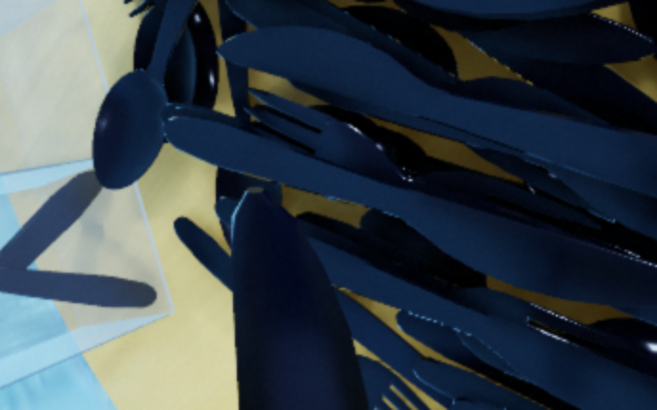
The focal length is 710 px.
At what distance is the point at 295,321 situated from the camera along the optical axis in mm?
80

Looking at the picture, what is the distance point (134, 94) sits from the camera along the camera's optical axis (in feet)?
0.885

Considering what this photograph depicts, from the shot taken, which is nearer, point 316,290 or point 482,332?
point 316,290

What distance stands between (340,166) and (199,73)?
0.089 metres

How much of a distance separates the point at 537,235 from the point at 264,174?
0.270 ft

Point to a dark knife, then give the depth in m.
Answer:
[310, 382], 0.084 m

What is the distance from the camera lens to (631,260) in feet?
0.592

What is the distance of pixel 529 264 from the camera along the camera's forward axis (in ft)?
0.626

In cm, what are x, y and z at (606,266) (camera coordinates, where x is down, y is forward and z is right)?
(1.6, 18.3, 6.9)

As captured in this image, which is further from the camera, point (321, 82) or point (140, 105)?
point (140, 105)

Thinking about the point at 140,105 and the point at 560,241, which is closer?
the point at 560,241

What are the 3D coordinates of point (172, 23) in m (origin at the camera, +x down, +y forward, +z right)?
(-0.063, 0.249, -0.054)

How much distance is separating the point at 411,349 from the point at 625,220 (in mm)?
94

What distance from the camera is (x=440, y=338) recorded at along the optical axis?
0.241 meters

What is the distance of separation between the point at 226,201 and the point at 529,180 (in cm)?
10.4

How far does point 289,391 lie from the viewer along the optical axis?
85mm

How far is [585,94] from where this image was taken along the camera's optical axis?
0.654ft

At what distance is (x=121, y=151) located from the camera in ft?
0.908
